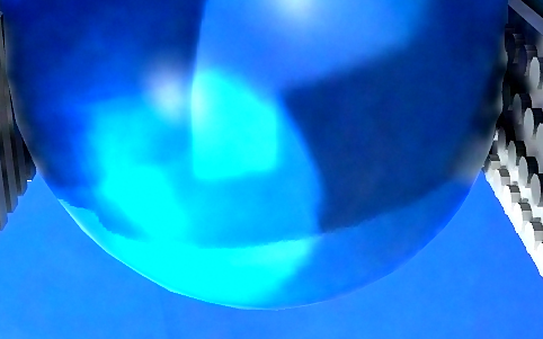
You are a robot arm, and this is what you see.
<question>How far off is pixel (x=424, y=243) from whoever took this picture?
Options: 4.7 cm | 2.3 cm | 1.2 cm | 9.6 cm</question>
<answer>9.6 cm</answer>
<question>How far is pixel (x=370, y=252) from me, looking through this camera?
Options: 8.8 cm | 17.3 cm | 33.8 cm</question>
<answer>8.8 cm</answer>
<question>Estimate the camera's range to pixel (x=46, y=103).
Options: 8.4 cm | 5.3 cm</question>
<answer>8.4 cm</answer>
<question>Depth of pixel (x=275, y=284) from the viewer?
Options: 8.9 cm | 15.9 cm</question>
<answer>8.9 cm</answer>
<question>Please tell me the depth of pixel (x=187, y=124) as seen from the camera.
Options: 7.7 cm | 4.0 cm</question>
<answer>7.7 cm</answer>
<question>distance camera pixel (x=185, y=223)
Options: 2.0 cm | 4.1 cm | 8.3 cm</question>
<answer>8.3 cm</answer>
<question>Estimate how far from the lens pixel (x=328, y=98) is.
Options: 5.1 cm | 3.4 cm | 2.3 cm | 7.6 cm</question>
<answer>7.6 cm</answer>
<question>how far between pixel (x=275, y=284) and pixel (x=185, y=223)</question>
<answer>1.3 cm.</answer>
